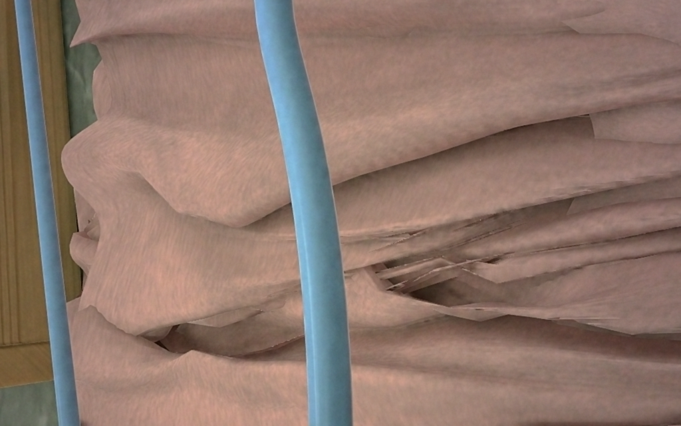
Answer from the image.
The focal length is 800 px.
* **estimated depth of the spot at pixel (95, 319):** 0.23 m.
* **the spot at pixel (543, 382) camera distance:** 0.15 m.
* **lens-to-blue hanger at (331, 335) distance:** 0.07 m.
